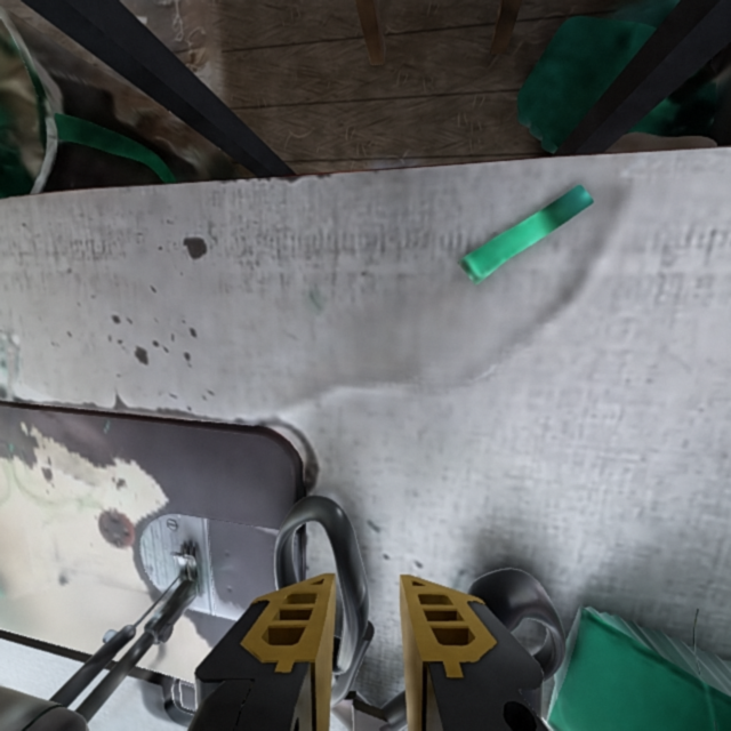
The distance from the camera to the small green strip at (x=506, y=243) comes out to 11.4 centimeters.
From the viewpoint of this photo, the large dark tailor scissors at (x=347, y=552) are 13.5 centimeters away.
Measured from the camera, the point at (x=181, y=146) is 63.2 centimeters away.
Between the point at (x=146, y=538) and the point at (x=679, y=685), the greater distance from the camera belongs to the point at (x=146, y=538).
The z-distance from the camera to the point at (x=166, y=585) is 18.4 centimeters.
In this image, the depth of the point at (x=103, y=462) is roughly 17.7 centimeters.
